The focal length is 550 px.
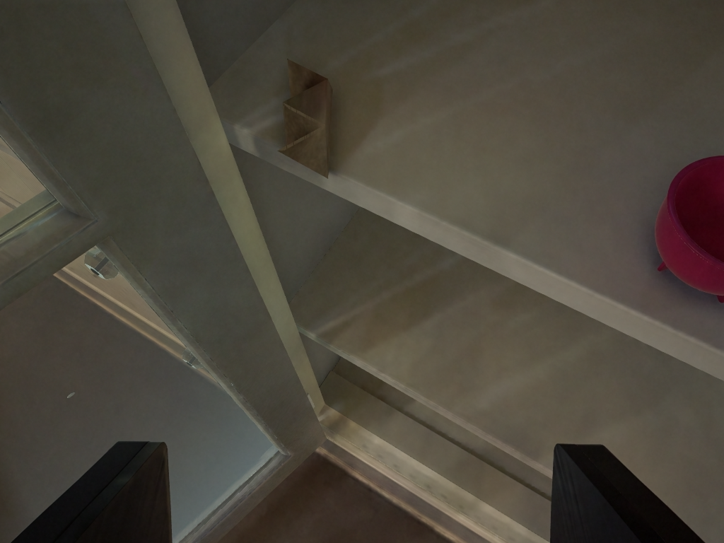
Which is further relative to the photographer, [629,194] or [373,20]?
[373,20]

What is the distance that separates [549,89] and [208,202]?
19.2 cm

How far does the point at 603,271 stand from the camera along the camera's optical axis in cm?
24.5

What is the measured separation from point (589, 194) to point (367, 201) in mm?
108

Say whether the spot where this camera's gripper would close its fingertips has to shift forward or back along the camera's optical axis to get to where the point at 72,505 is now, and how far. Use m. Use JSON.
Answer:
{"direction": "back", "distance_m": 0.026}

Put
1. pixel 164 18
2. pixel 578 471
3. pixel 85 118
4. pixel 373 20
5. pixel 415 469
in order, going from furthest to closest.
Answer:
pixel 415 469
pixel 373 20
pixel 164 18
pixel 85 118
pixel 578 471

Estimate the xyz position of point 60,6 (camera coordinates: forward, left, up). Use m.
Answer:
(0.173, 0.095, 0.083)

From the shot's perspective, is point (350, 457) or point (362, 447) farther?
point (350, 457)

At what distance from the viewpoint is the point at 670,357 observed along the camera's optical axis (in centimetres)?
51.5

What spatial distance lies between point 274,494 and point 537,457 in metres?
0.49

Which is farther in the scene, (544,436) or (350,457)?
(350,457)

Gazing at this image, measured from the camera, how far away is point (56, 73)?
186mm

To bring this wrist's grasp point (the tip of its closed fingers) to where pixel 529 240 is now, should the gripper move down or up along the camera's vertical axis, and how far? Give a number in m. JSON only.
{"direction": "up", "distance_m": 0.049}

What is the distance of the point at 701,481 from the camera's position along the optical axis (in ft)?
1.52

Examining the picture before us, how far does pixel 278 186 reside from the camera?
0.43 metres

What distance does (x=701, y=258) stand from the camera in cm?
21.1

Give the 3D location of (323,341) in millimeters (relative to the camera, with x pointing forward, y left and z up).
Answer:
(544, 38, -70)

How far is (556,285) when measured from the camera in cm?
25.1

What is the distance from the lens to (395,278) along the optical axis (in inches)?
22.41

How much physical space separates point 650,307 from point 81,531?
0.23 m

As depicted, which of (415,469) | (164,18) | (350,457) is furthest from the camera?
(350,457)

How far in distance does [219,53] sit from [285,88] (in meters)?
0.04

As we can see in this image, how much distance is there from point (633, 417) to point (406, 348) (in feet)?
0.69

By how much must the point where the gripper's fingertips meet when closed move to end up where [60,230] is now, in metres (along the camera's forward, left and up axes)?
(0.145, 0.128, 0.052)

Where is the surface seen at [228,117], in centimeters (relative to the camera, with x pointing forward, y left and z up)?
(30.0, 7.3, 8.4)

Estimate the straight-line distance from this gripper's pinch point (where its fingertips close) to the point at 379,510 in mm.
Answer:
802

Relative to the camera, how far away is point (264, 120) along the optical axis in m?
0.30
